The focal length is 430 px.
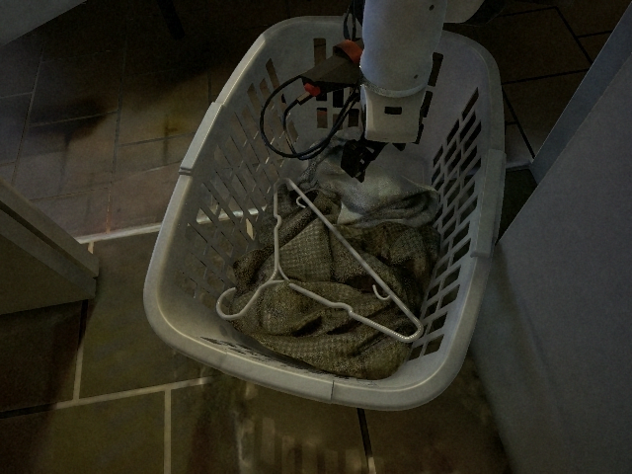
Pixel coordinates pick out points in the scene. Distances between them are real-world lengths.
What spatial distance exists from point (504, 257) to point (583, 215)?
0.550 ft

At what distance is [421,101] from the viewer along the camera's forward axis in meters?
0.520

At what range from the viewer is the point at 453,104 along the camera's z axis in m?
0.744

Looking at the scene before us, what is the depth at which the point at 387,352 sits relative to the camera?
611 mm

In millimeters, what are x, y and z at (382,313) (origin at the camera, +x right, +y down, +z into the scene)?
(100, 115, 643)

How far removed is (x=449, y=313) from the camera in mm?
520

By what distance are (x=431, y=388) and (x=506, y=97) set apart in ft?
2.457

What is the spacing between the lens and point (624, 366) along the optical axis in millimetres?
337

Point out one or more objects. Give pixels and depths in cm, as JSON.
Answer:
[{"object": "white coat hanger", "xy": [404, 307], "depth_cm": 57.8}, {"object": "white laundry basket", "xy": [466, 55], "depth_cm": 67.9}]

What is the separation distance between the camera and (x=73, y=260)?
0.739 m

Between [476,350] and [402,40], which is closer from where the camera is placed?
[402,40]

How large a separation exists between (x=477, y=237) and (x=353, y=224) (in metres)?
0.273

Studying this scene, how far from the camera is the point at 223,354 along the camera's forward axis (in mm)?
482

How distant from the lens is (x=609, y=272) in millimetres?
335

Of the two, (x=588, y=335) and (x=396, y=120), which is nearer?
(x=588, y=335)

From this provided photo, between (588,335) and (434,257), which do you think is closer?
(588,335)

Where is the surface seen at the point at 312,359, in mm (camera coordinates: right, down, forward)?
(-5, 174, 606)

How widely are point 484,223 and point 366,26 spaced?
268mm
